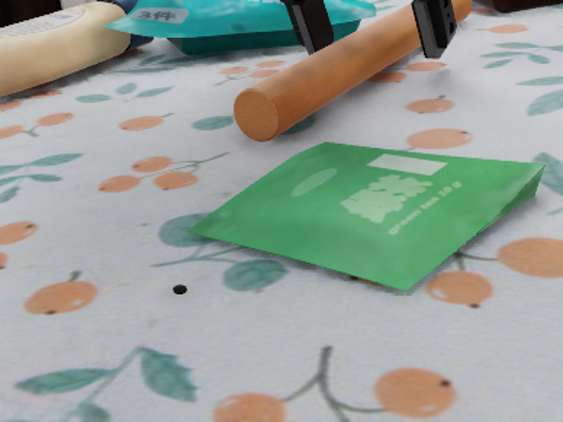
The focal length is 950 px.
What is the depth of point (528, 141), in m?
0.40
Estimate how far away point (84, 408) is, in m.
0.26
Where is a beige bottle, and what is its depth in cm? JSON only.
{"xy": [48, 39], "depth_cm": 60.9}
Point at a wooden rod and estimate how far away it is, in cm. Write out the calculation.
Pixel: (305, 80)
Edge pixels: (317, 52), (340, 95)
Apparent size = sqrt((340 - 317)**2 + (95 - 52)**2) = 49 px
Physical size ~ 2.5 cm
Distance from the camera = focal length * physical size / apparent size = 950 * 2.5 / 49 = 48.5 cm
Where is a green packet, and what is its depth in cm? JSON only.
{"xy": [308, 200], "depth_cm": 34.5}
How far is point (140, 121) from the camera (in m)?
0.52
